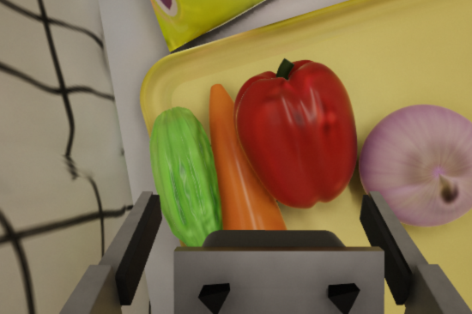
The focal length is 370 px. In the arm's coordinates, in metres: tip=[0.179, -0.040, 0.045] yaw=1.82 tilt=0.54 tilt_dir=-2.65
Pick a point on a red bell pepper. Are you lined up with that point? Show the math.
Red bell pepper: pixel (290, 135)
Going straight down, the gripper lands at: (277, 194)
Offset right in the picture ~ 0.010 m
Offset up in the picture ~ 0.037 m
Picture right, in the arm's axes = (cos(yaw), sin(yaw)) = (cos(1.82), sin(1.82)) = (-0.247, 0.969)
Picture up, in the arm's axes = (-sin(yaw), cos(yaw)) = (-0.969, -0.247)
Move = offset right * picture right + offset up * picture up = 0.010 * (-0.247, 0.969) + 0.037 * (-0.969, -0.247) = (-0.038, 0.001) m
New position = tip + move = (0.179, -0.040) + (-0.038, 0.001) = (0.141, -0.039) m
Length of the move = sqrt((-0.038)**2 + 0.001**2) = 0.038 m
Lined up (within 0.02 m)? 0.038 >= 0.02, so no
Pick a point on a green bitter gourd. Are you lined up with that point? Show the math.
Green bitter gourd: pixel (180, 150)
Going straight down, the gripper lands at: (277, 194)
Offset right in the picture ~ -0.069 m
Offset up in the picture ~ 0.031 m
Picture right, in the arm's axes = (cos(yaw), sin(yaw)) = (cos(1.82), sin(1.82)) = (-0.247, 0.969)
Picture up, in the arm's axes = (-sin(yaw), cos(yaw)) = (-0.969, -0.247)
Move = offset right * picture right + offset up * picture up = -0.069 * (-0.247, 0.969) + 0.031 * (-0.969, -0.247) = (-0.013, -0.075) m
New position = tip + move = (0.179, -0.040) + (-0.013, -0.075) = (0.166, -0.115) m
Length of the move = sqrt((-0.013)**2 + (-0.075)**2) = 0.076 m
Lined up (within 0.02 m)? 0.076 >= 0.02, so no
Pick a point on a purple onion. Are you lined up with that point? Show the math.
Purple onion: pixel (439, 181)
Going straight down, the gripper lands at: (277, 194)
Offset right in the picture ~ 0.097 m
Offset up in the picture ~ 0.009 m
Picture right, in the arm's axes = (cos(yaw), sin(yaw)) = (cos(1.82), sin(1.82)) = (-0.247, 0.969)
Picture up, in the arm's axes = (-sin(yaw), cos(yaw)) = (-0.969, -0.247)
Move = offset right * picture right + offset up * picture up = 0.097 * (-0.247, 0.969) + 0.009 * (-0.969, -0.247) = (-0.033, 0.092) m
New position = tip + move = (0.179, -0.040) + (-0.033, 0.092) = (0.146, 0.052) m
Length of the move = sqrt((-0.033)**2 + 0.092**2) = 0.098 m
Lined up (within 0.02 m)? 0.098 >= 0.02, so no
